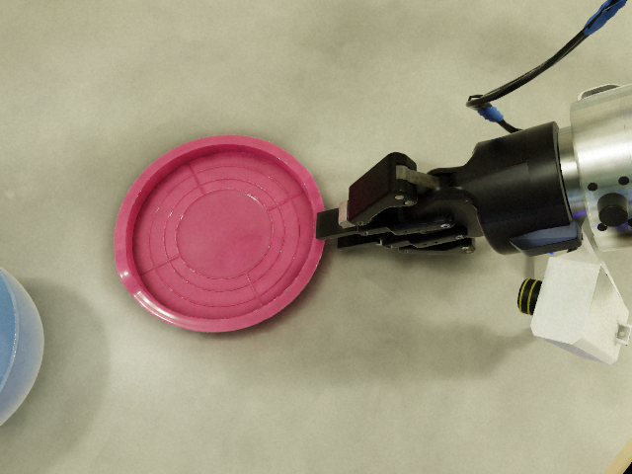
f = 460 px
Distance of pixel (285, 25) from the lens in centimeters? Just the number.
47.3

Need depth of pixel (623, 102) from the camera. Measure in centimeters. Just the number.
22.7

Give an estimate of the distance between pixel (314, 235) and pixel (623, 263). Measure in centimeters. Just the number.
25.6

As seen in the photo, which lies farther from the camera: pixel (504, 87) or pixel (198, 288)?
pixel (198, 288)

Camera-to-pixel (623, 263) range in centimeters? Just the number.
37.7

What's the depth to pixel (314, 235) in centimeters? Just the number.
37.5

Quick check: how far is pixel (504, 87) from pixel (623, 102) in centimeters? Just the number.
5.7

